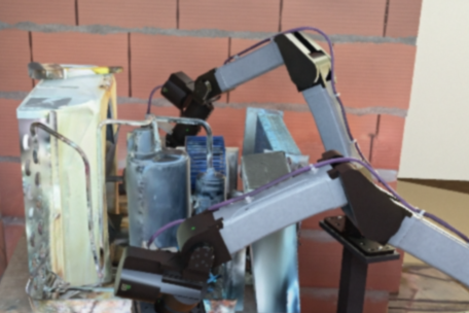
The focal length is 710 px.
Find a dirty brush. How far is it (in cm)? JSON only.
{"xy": [51, 72], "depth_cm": 135.5}
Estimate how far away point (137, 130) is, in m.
1.193
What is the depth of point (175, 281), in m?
0.996
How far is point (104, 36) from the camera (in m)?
2.091
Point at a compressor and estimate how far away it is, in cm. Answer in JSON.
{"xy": [157, 172], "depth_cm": 118.2}
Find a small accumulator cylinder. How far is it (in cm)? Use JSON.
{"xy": [202, 195], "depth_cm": 122.5}
